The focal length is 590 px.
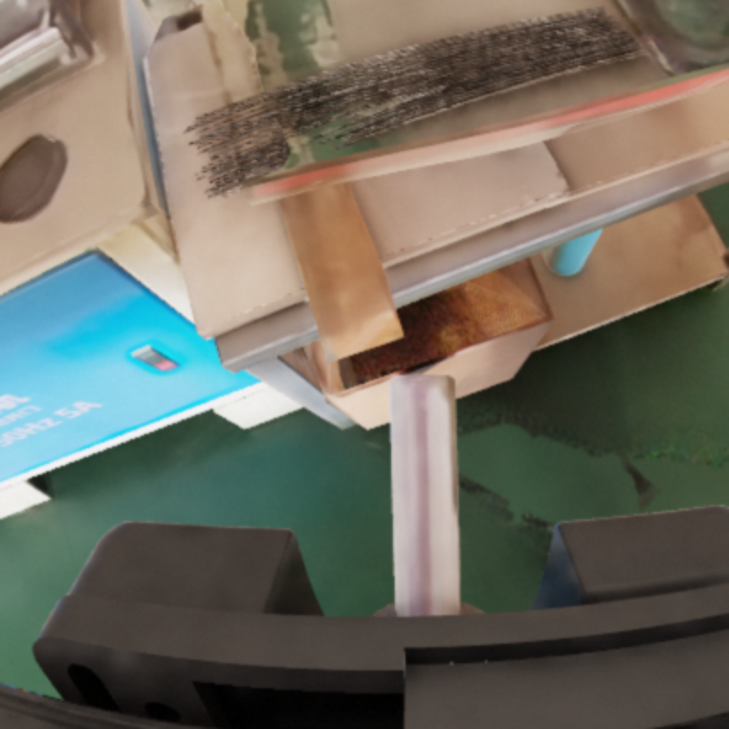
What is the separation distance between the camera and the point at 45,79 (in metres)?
0.369

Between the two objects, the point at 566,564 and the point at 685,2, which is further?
the point at 685,2

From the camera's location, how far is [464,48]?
1.386 feet

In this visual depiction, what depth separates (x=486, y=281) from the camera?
2.344ft

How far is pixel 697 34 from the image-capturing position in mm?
368

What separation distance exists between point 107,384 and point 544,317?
0.487 meters

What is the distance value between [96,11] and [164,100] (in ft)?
0.345

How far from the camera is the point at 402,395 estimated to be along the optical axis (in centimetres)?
13.9

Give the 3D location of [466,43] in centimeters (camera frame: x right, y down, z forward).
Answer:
(8.3, -27.1, 44.1)

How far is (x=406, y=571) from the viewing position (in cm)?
13.5

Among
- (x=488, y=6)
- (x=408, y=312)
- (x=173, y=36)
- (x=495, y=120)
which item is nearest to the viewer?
(x=495, y=120)

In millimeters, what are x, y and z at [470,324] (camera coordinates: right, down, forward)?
(157, -59, 861)

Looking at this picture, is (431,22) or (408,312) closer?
(431,22)

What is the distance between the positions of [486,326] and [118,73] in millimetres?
601

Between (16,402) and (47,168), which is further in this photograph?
(16,402)

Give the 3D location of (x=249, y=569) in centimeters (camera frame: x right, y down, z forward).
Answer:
(-1.0, 1.7, 4.8)

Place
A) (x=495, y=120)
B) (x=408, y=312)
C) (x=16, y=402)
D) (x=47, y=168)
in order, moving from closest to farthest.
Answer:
(x=47, y=168) → (x=495, y=120) → (x=16, y=402) → (x=408, y=312)

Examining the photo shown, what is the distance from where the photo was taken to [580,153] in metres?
0.417

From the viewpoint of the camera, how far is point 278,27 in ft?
1.400

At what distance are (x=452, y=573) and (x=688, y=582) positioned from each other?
9.9 cm

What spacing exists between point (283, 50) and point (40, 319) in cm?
30.1

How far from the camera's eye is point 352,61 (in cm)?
44.2

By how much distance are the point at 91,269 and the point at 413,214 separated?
0.246m
